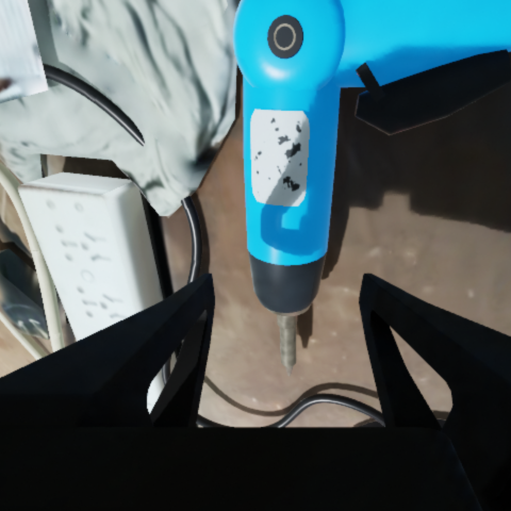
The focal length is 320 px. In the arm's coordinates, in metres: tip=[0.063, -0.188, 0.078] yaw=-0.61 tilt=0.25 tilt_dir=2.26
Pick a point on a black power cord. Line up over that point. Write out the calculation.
Black power cord: at (17, 301)
Going straight down, the gripper lands at: (300, 252)
Error right in the image ≈ -0.222 m
Error up in the image ≈ -0.081 m
Image right, in the arm's axes = (cos(yaw), sin(yaw)) = (cos(-0.61), sin(-0.61)) = (0.820, -0.573)
Image up, in the arm's axes = (-sin(yaw), cos(yaw)) = (0.573, 0.820)
Move = error right * image right + error up * image up = -0.222 * (0.820, -0.573) + (-0.081) * (0.573, 0.820) = (-0.228, 0.061) m
Goal = tip + move = (0.063, -0.188) + (-0.228, 0.061) = (-0.165, -0.127) m
Length of the move = sqrt((-0.228)^2 + 0.061^2) = 0.236 m
Already lined up (within 0.02 m)? 0.236 >= 0.02, so no
